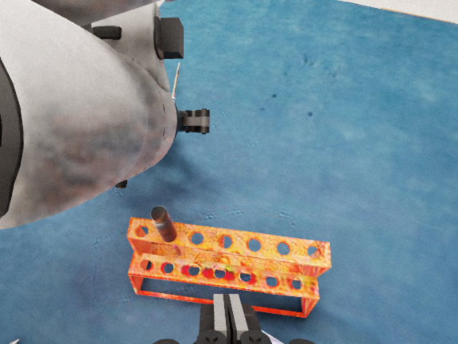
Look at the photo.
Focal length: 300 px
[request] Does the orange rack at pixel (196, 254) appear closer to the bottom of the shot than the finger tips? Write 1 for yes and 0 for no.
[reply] 0.
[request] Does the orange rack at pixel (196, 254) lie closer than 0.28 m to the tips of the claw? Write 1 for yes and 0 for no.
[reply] 1
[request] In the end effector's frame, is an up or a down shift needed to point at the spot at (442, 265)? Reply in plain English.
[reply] For pointing at the spot at (442, 265), the required vertical shift in the gripper's own frame is down.
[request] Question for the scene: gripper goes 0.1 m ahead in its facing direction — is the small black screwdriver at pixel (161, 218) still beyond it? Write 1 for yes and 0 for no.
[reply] 0
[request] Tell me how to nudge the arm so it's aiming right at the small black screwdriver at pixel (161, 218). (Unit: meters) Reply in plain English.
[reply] Centering the claw on the small black screwdriver at pixel (161, 218) means moving it 0.04 m to the left and 0.04 m up.
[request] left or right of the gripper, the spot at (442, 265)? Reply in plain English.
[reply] Relative to the end effector, the spot at (442, 265) falls on the right.
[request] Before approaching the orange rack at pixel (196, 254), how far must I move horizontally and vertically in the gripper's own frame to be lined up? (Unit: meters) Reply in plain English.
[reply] To center the orange rack at pixel (196, 254) on the tool axis, the gripper moves 0.02 m to the left and 0.03 m down.
